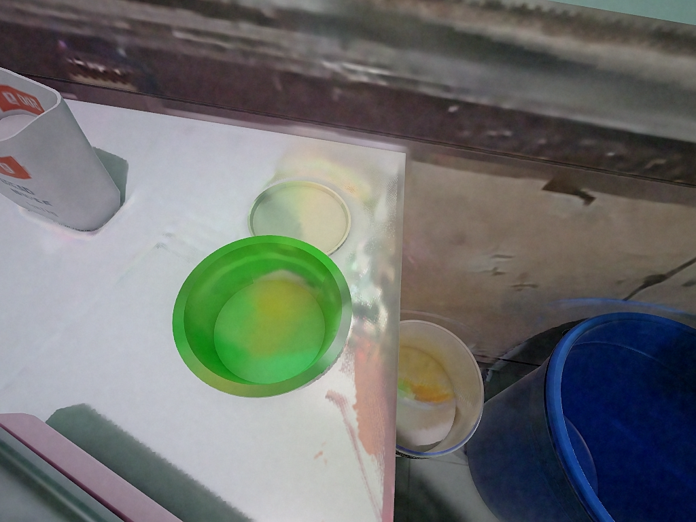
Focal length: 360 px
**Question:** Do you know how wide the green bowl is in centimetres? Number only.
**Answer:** 15.1

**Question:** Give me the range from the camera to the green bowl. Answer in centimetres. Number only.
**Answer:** 36.5

